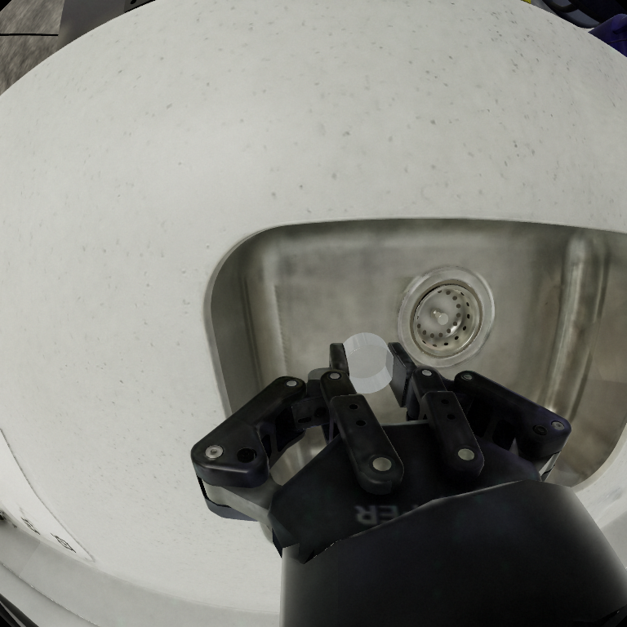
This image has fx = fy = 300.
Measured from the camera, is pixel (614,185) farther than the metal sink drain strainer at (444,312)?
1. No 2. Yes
1
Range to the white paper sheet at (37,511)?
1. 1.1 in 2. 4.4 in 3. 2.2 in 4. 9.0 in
4
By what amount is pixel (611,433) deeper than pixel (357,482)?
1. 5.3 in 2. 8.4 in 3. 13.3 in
1
